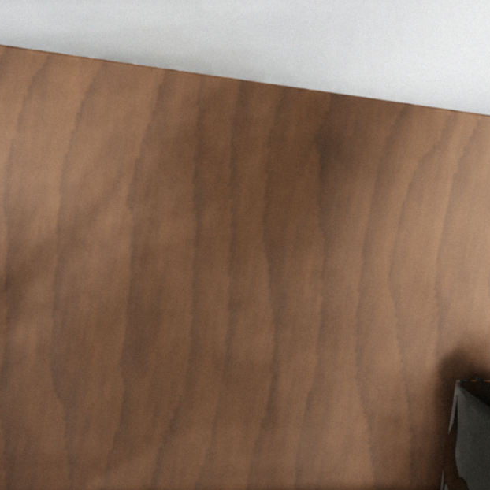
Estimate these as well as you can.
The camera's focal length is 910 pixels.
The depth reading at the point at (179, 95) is ten centimetres.
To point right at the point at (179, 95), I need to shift zero centimetres left and four centimetres up.
